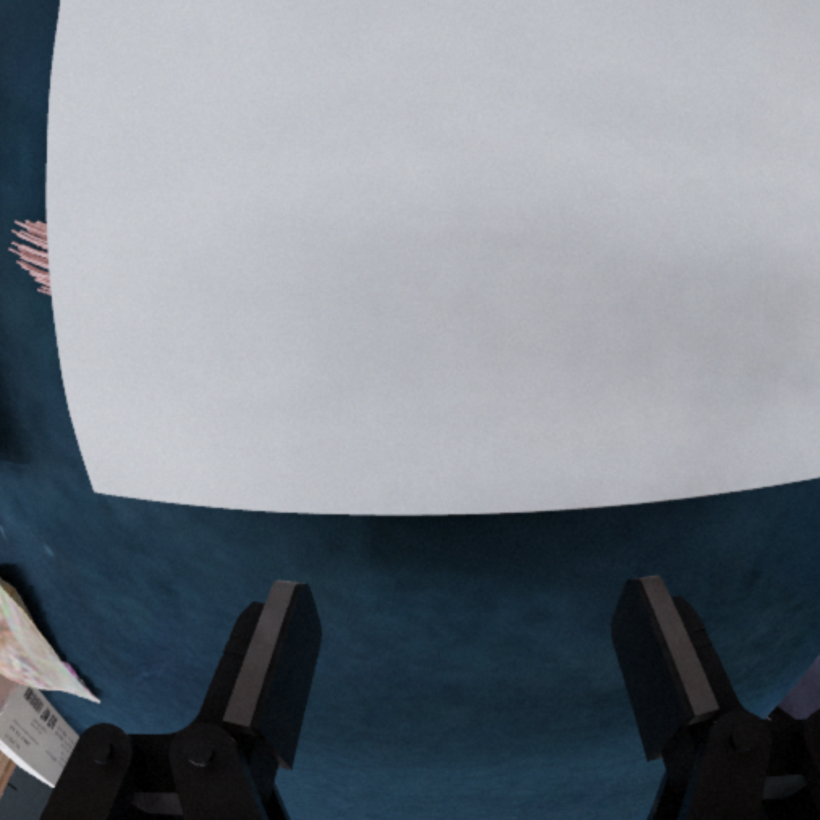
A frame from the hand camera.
Q: how much further forward from the jaw tips to point 68,330
Answer in centimetres. Return JSON.
A: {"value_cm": 1.5}
Q: Exercise: find the lateral displacement from the fingertips to point 68,330. Answer in centimetres. Return JSON. Use signs: + is right.
A: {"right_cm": -9.5}
